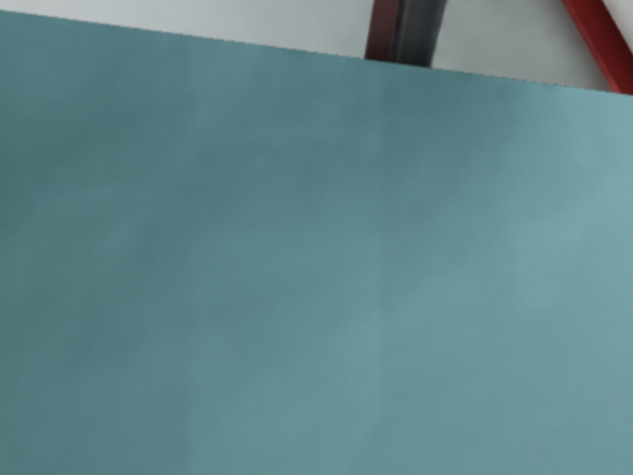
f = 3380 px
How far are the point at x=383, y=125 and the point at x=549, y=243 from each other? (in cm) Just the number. 2.5
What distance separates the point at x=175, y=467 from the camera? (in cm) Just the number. 36.4
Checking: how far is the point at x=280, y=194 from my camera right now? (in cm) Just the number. 38.7
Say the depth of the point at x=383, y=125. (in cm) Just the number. 39.3
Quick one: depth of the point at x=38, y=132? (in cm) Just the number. 39.2
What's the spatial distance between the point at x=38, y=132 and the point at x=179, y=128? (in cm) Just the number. 1.6
